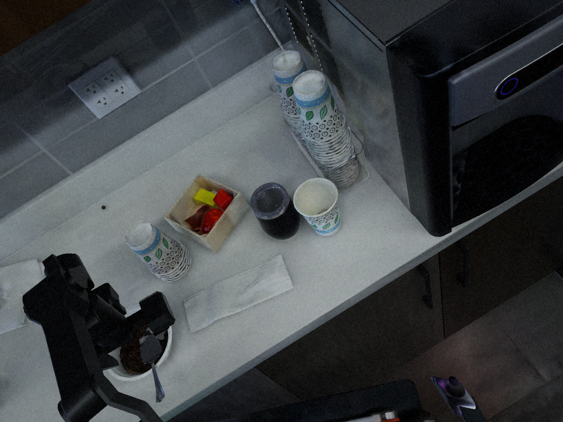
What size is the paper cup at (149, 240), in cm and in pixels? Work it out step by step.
Physical span ~ 13.3 cm
Edge pixels: (133, 224), (176, 268)
Span in pixels = sqrt((176 - 133)**2 + (268 - 224)**2) = 62 px
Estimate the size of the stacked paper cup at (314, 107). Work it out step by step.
Physical span ~ 13.4 cm
Edge pixels: (298, 75), (330, 139)
Span in pixels = sqrt((330 - 298)**2 + (139 - 75)**2) = 72 px
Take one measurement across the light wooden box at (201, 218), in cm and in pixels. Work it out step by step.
Physical span ~ 14.4 cm
Edge pixels: (188, 237), (225, 185)
Span in pixels = sqrt((225 - 188)**2 + (237 - 185)**2) = 64 px
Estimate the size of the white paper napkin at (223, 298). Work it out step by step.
Physical span ~ 23.1 cm
Edge pixels: (186, 315), (288, 271)
Span in pixels = sqrt((288 - 186)**2 + (315 - 271)**2) = 111 px
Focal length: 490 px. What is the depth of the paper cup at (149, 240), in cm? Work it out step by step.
Distance = focal length * physical span / span in pixels = 490 * 13.3 / 62 = 105.1 cm
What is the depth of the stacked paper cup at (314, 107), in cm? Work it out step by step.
Distance = focal length * physical span / span in pixels = 490 * 13.4 / 72 = 91.2 cm
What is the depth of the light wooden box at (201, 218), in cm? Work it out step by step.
Distance = focal length * physical span / span in pixels = 490 * 14.4 / 64 = 110.2 cm
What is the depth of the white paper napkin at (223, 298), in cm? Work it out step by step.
Distance = focal length * physical span / span in pixels = 490 * 23.1 / 111 = 102.0 cm
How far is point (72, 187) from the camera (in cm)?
122.5
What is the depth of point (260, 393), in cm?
117.5
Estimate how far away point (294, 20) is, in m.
1.010
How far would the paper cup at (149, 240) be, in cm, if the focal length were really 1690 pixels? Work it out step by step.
Distance = focal length * physical span / span in pixels = 1690 * 13.3 / 62 = 362.5 cm
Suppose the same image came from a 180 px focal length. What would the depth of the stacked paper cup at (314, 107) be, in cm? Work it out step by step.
Distance = focal length * physical span / span in pixels = 180 * 13.4 / 72 = 33.5 cm
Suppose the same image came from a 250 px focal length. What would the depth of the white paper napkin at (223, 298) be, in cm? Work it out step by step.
Distance = focal length * physical span / span in pixels = 250 * 23.1 / 111 = 52.0 cm
